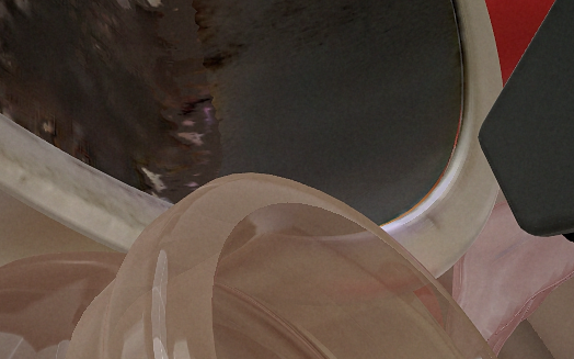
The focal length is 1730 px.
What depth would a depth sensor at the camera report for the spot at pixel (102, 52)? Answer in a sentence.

That's 391 millimetres.

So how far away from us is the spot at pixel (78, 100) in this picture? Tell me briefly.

About 373 millimetres.

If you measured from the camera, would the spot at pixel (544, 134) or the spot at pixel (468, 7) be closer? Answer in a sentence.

It's the spot at pixel (544, 134).

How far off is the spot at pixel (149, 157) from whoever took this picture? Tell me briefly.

386 millimetres, roughly.

